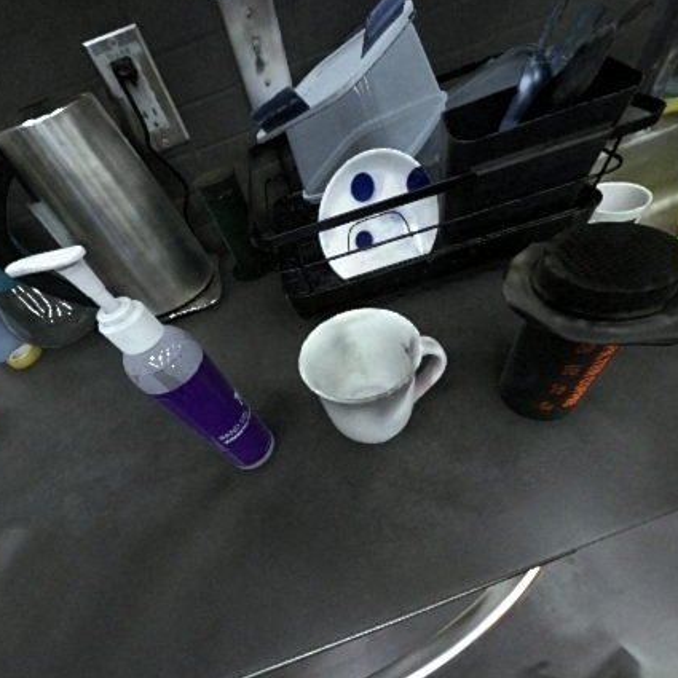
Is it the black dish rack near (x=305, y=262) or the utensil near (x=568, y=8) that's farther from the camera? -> The black dish rack
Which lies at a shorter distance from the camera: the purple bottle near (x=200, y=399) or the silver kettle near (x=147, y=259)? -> The purple bottle
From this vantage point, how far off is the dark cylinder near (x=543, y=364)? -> 220 mm
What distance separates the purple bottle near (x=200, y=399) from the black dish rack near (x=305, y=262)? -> 336 mm
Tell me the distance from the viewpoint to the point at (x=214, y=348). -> 419 mm
